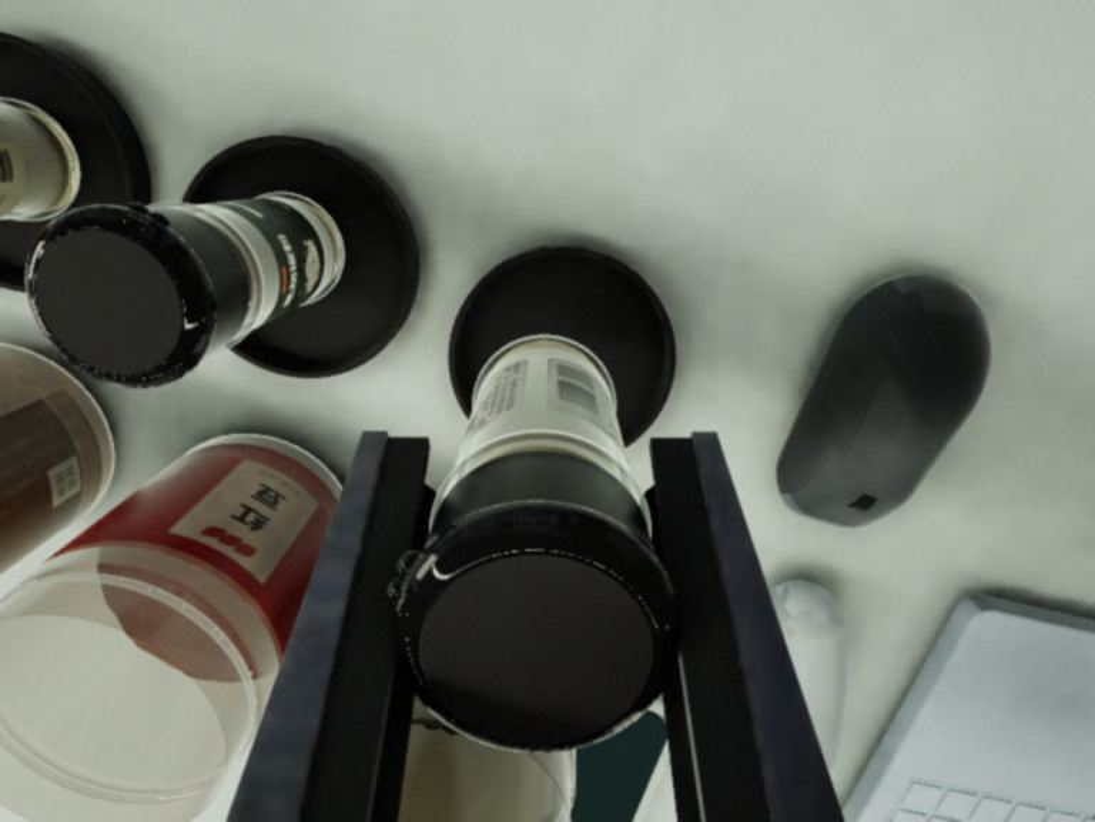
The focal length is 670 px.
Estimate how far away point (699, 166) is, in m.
0.240
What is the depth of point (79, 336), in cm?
14.8
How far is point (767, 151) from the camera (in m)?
0.238
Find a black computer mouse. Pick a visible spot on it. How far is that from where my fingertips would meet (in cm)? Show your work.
Where the fingertips would meet: pixel (540, 467), depth ≈ 12.8 cm
Black computer mouse: pixel (893, 340), depth ≈ 23.2 cm
Ahead = object depth - fingertip depth = 23.2 - 12.8 = 10.4 cm
Right of the fingertips ≈ 12.2 cm
Down from the fingertips ≈ -3.5 cm
Distance = √(ahead² + right² + down²) = √(10.4² + 12.2² + (-3.5)²) = 16.4 cm
